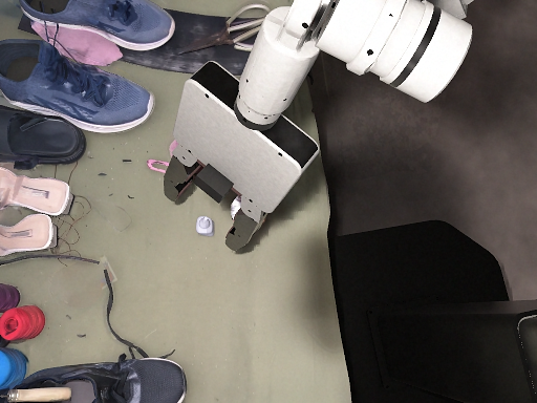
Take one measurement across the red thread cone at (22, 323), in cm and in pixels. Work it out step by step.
True size: about 4.6 cm
Edges: (22, 306), (22, 338)
Size in the image = 338 - 306 = 32 px
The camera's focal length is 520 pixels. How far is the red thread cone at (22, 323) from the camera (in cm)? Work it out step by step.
Distance = focal length * true size / size in the image = 520 * 4.6 / 32 = 74.8 cm
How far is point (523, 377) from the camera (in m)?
0.65
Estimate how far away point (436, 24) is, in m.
0.37
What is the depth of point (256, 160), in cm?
56.0
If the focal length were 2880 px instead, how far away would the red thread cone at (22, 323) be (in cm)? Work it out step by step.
Distance = focal length * true size / size in the image = 2880 * 4.6 / 32 = 414.0 cm
